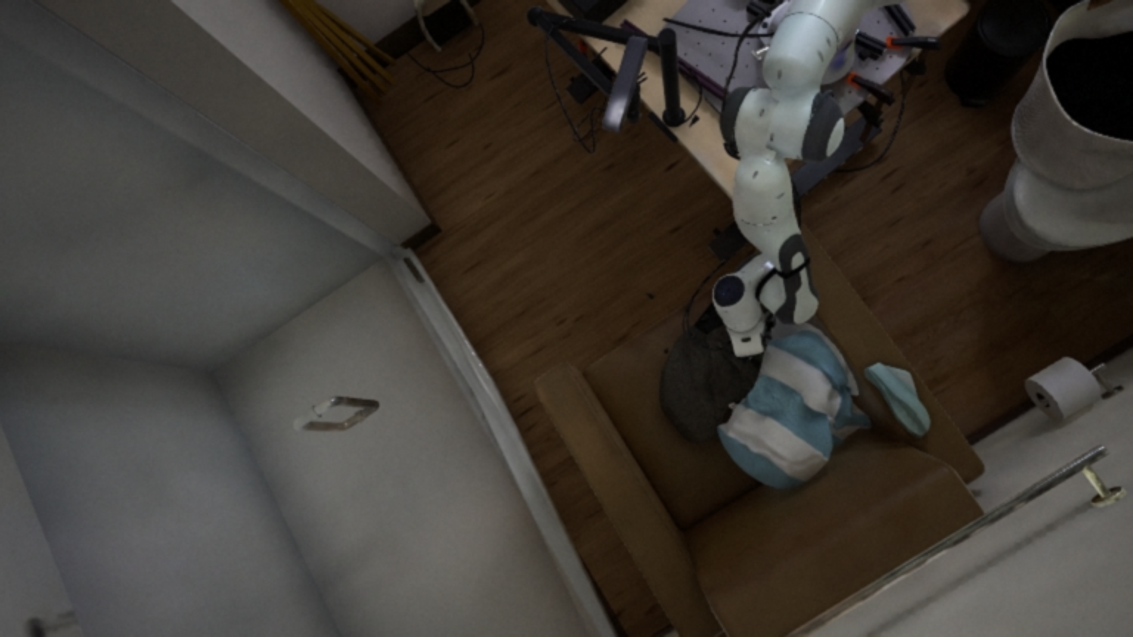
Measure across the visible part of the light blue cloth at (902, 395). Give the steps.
True span ≈ 17.1 cm
Edge pixels: (878, 362), (927, 429)
Span in the image = √((927 - 878)² + (429 - 362)²) = 83 px
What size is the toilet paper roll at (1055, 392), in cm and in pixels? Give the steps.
True span ≈ 14.7 cm
Edge pixels: (1035, 405), (1089, 372)
Span in the image = √((1089 - 1035)² + (405 - 372)²) = 63 px
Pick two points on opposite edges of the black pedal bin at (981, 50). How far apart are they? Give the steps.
True span ≈ 20.3 cm
Edge pixels: (969, 26), (1020, 69)
Span in the image = √((1020 - 969)² + (69 - 26)²) = 67 px
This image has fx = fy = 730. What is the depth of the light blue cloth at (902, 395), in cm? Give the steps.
Depth = focal length × true span / span in the image = 730 × 17.1 / 83 = 150.4 cm
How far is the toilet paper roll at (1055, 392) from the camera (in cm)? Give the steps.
Depth = focal length × true span / span in the image = 730 × 14.7 / 63 = 170.3 cm
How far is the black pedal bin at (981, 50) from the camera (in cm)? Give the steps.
Depth = focal length × true span / span in the image = 730 × 20.3 / 67 = 221.2 cm
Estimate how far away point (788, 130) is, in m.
1.25
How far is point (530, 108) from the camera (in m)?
2.67
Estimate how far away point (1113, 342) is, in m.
2.21
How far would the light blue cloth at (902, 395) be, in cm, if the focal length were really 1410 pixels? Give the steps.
Depth = focal length × true span / span in the image = 1410 × 17.1 / 83 = 290.5 cm
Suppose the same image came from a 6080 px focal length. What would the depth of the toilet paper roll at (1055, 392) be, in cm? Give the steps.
Depth = focal length × true span / span in the image = 6080 × 14.7 / 63 = 1418.7 cm
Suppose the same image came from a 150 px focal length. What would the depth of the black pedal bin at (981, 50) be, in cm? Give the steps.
Depth = focal length × true span / span in the image = 150 × 20.3 / 67 = 45.4 cm
